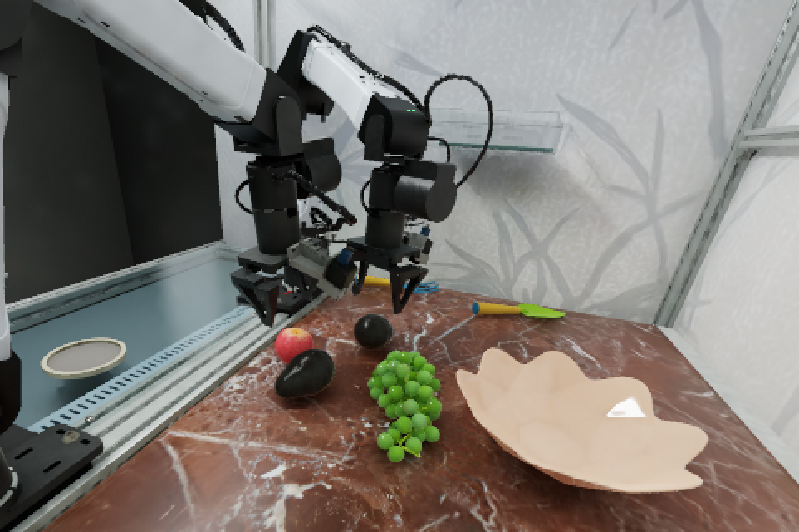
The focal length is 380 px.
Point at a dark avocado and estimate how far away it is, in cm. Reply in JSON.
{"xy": [308, 366], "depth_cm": 50.0}
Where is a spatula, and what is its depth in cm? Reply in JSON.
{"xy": [490, 310], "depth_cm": 82.3}
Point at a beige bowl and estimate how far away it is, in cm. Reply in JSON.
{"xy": [600, 413], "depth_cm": 49.0}
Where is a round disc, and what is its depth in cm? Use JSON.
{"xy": [55, 361], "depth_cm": 54.6}
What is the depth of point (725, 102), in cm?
72.5
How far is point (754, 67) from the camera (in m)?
0.695
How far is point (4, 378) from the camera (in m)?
0.285
